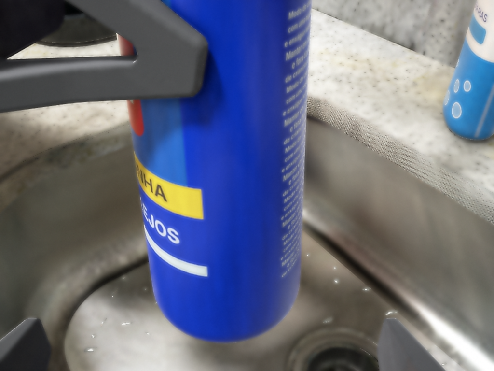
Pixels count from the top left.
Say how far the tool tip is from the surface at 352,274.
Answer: 32.3cm
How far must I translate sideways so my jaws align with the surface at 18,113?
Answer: 18.3cm left
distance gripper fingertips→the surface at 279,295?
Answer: 5.6cm
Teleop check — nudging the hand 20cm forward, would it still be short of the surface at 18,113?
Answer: yes
